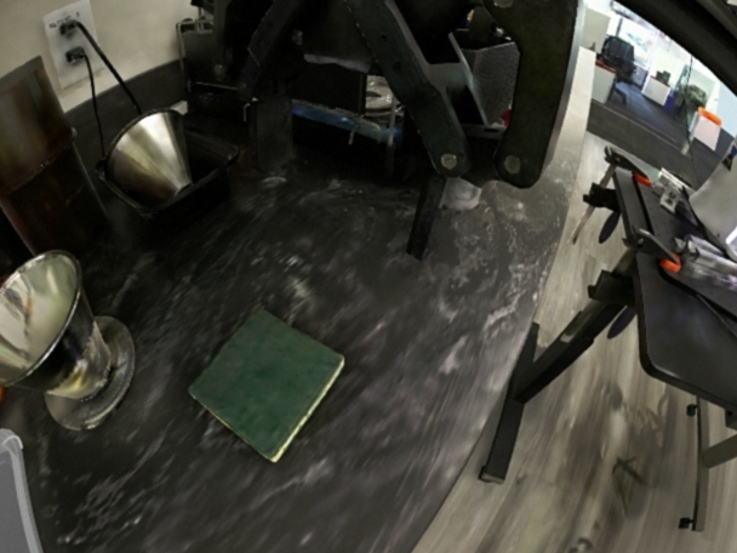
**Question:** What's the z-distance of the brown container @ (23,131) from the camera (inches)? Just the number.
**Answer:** 6.3

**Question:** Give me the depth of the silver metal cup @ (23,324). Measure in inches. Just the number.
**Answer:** 6.4

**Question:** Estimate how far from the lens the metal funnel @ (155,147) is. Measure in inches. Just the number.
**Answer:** 11.1

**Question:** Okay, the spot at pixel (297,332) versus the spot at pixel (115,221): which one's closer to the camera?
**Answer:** spot at pixel (297,332)

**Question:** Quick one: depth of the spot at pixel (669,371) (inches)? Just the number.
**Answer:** 10.3

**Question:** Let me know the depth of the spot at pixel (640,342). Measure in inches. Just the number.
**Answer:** 11.8

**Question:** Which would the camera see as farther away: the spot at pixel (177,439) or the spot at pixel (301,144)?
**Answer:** spot at pixel (301,144)

